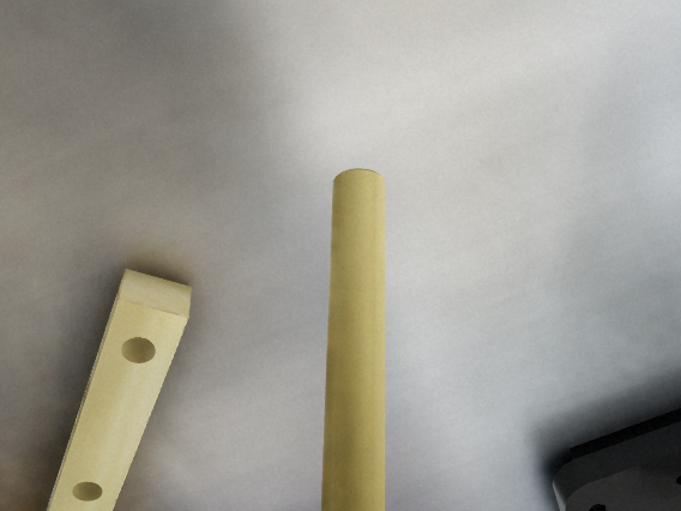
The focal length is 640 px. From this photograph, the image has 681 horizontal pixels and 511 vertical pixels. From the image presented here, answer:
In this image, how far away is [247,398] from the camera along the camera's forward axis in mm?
188

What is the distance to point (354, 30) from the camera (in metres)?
0.139

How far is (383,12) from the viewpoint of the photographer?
13.8 centimetres

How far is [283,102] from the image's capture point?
0.477 ft

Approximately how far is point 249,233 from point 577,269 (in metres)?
0.092

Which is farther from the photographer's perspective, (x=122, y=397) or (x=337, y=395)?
(x=122, y=397)

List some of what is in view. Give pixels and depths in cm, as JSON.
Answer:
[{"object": "dowel", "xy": [355, 431], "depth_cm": 9.0}, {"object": "light wooden holed bar", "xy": [122, 382], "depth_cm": 16.1}]

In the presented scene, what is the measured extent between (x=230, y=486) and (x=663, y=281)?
14.8 cm

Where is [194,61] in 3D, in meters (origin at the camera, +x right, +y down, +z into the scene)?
(-0.032, -0.042, 0.138)

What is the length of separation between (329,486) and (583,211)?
0.376 feet

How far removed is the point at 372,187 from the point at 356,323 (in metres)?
0.024

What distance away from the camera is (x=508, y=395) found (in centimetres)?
20.2

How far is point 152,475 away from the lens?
7.82 inches

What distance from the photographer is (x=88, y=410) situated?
0.537 ft

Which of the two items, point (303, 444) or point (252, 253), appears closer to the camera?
point (252, 253)

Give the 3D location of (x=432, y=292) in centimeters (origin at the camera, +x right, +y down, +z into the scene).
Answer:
(2.6, 1.0, 17.8)

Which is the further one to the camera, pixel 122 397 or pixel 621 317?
pixel 621 317

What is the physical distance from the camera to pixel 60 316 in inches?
6.51
